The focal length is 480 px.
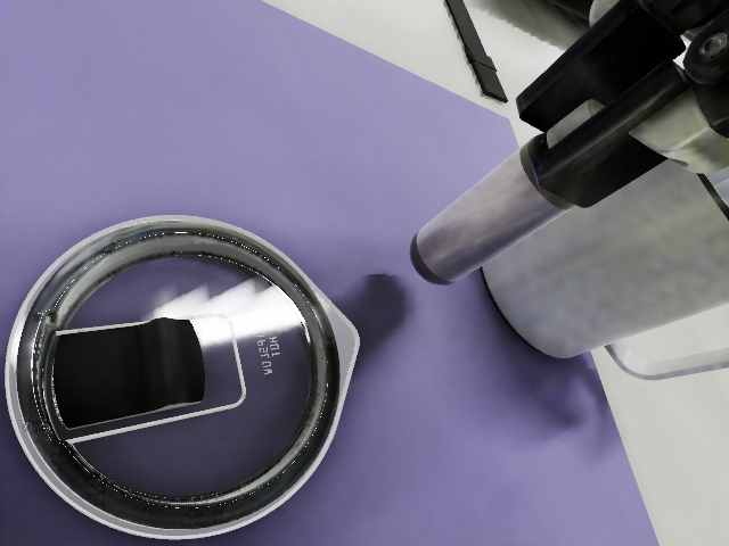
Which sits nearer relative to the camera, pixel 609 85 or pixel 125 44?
pixel 609 85

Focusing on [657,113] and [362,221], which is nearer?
[657,113]

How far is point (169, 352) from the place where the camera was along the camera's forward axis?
0.124m

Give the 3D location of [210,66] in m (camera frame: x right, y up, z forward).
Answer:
(-0.062, 0.083, 0.192)

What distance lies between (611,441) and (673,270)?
0.341ft

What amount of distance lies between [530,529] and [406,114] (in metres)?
0.204

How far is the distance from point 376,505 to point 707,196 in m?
0.149

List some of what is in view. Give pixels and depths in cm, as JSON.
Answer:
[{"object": "thermos cup lid", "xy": [168, 422], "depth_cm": 12.3}, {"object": "grey cylinder", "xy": [458, 238], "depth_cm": 15.8}]

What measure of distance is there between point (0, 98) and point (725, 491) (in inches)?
15.51

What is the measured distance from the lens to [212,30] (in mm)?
202

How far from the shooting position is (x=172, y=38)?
0.187 meters

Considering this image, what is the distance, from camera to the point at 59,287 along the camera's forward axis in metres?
0.113

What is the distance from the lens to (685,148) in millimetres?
96

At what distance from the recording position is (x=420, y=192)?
23.5 centimetres

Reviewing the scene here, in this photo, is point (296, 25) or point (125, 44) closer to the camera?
point (125, 44)

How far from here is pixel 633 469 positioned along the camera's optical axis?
0.240 metres

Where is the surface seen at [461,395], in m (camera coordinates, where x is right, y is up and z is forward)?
(0.039, -0.049, 0.191)

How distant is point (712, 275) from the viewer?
170 millimetres
